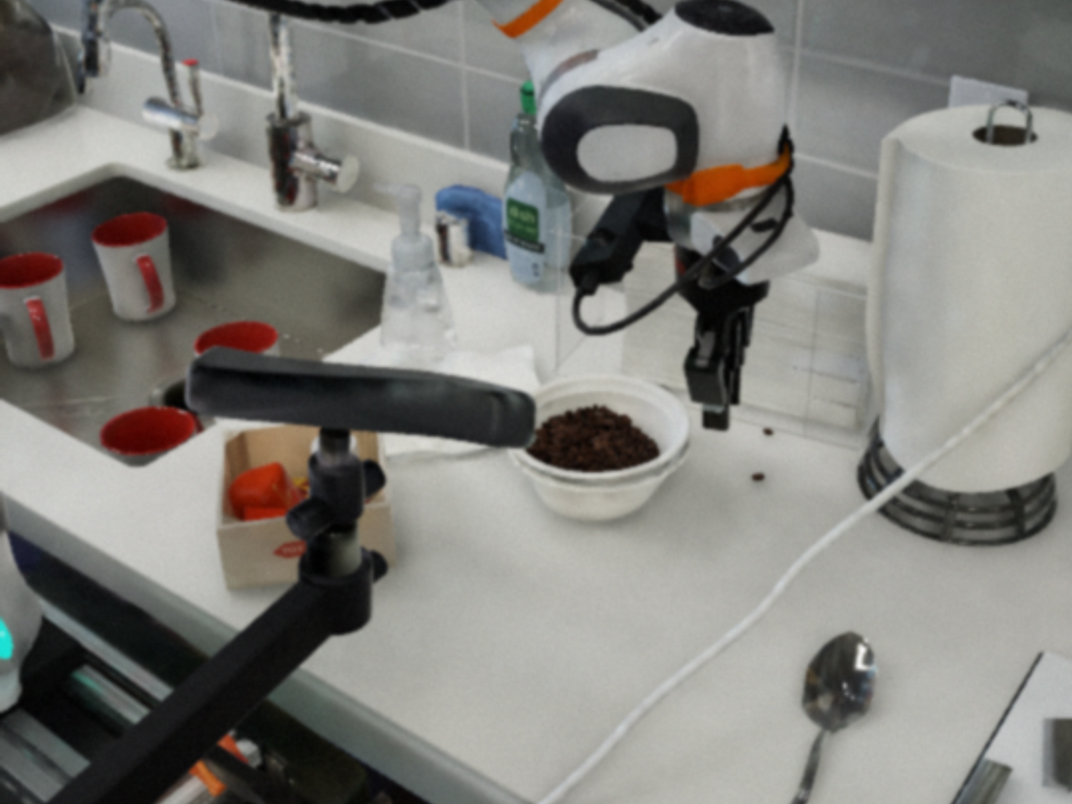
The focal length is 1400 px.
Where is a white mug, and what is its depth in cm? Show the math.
Position in the image: (141, 247)
Endpoints: (126, 214), (143, 319)
Size in pixels = sqrt((143 - 126)^2 + (319 - 214)^2) = 106 px
Physical size ≈ 13.6 cm
Depth = focal length * physical size / size in pixels = 1400 * 13.6 / 106 = 179.6 cm
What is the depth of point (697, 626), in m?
1.053
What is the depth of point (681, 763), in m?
0.938
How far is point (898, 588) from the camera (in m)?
1.091
